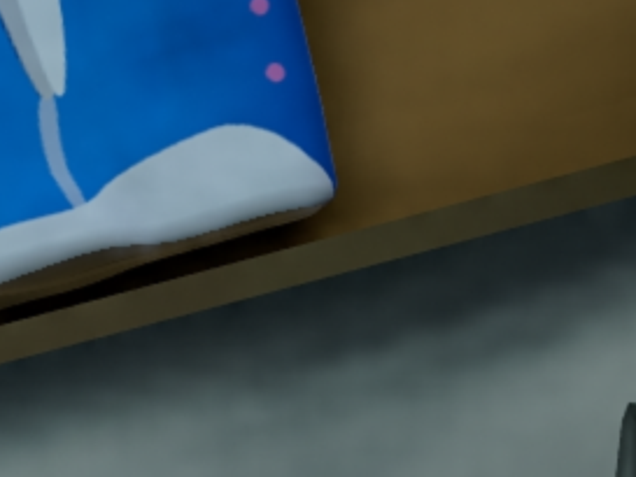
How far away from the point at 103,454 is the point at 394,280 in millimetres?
79

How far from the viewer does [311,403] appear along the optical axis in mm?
189

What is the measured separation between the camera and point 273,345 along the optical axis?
0.19m

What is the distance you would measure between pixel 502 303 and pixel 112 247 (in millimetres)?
90

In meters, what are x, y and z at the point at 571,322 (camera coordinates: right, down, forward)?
(0.057, 0.019, 0.192)

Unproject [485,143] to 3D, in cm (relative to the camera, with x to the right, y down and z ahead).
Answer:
(3.8, -2.1, 19.1)

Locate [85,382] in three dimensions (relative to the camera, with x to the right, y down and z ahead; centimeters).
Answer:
(-5.4, 3.4, 18.8)

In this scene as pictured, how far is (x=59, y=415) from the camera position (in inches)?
7.37

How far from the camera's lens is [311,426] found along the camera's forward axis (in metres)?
0.19

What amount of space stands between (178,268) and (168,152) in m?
0.04

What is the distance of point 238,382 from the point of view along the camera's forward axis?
0.619ft

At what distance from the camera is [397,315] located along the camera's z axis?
0.625 feet

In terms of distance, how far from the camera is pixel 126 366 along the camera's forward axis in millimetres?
188

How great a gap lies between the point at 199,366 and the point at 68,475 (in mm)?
40

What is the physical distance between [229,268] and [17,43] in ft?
0.26

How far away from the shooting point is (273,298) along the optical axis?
190 millimetres

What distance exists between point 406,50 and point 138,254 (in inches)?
3.05

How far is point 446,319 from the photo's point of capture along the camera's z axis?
19.1cm
